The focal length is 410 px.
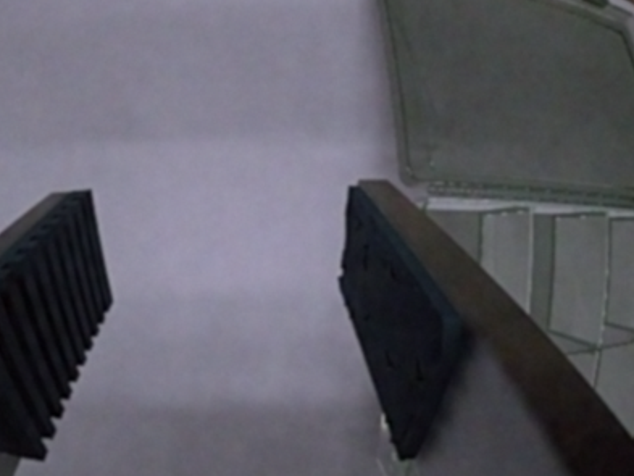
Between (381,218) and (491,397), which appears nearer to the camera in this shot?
(491,397)

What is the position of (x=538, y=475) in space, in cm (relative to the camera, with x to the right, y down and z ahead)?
(1.6, 1.6, 2.3)

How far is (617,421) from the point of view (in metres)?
0.02

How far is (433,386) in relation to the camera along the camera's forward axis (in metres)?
0.04

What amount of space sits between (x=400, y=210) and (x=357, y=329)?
0.83 inches

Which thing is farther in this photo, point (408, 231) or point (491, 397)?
point (408, 231)

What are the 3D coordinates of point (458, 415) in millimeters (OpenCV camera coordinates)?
(14, 17, 36)

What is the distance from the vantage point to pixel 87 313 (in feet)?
0.21

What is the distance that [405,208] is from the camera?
0.06 m

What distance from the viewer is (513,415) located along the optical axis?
0.03 metres

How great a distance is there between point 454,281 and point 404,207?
22mm

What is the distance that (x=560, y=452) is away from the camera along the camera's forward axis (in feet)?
0.07

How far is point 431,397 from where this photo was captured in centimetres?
4.0

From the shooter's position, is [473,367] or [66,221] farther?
[66,221]

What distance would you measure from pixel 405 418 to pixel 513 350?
18 mm

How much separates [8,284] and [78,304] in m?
0.02

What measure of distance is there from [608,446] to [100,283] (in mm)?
78

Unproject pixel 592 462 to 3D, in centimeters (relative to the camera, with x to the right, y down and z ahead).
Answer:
(1.9, 1.4, 2.0)

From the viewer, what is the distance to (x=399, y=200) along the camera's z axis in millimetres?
64

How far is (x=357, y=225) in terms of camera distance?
6.4cm

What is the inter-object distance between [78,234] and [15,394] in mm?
31
